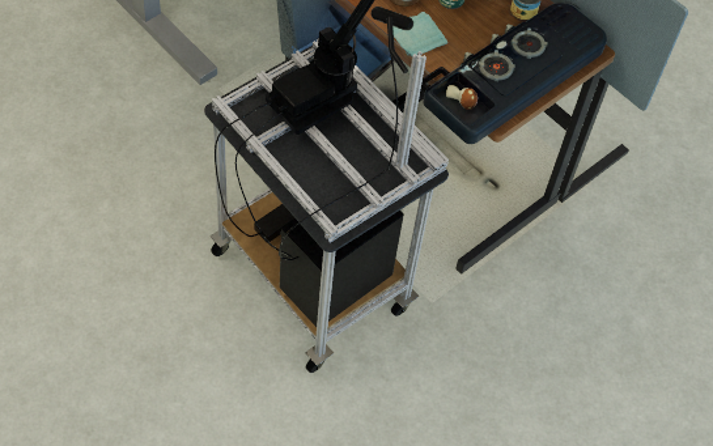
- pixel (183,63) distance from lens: 12.5 ft
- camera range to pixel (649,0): 9.5 ft
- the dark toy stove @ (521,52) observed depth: 9.8 ft
